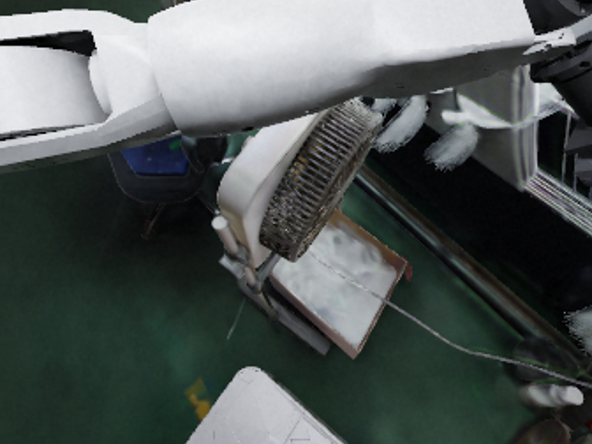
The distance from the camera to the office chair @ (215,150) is 108.4 centimeters.
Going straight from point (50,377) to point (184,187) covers 78.3 centimeters.
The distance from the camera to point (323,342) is 116.1 centimeters.
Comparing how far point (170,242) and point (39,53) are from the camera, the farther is point (170,242).
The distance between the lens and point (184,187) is 101.4 centimeters.
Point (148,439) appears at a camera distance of 112.0 centimeters.
